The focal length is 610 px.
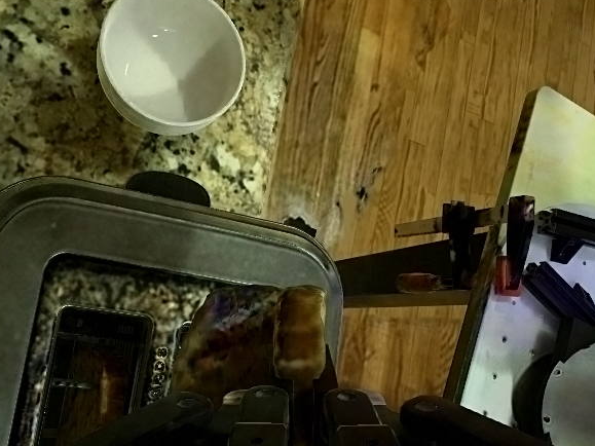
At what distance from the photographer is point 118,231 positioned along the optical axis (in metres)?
0.27

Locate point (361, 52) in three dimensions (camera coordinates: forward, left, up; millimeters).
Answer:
(1693, -173, 463)

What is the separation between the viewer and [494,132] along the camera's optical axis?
1.86 meters

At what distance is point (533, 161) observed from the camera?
2.305ft

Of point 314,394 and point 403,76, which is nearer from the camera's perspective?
point 314,394

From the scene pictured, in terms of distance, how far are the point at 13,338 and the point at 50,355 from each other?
0.02 meters

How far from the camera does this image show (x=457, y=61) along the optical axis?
1.83 metres

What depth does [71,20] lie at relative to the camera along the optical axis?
469mm

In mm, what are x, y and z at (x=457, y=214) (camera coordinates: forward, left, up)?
(725, -188, 10)

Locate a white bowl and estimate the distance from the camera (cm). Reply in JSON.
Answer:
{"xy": [185, 49], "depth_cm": 49.4}

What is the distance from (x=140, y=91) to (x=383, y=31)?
4.520 ft

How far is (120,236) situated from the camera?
270mm

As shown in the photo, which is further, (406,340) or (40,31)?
(406,340)

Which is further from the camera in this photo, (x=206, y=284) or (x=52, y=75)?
(x=52, y=75)

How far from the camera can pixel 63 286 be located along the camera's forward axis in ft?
0.87

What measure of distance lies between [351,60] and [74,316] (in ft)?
4.93

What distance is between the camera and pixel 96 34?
1.561ft

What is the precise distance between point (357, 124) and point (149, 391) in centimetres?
144.0
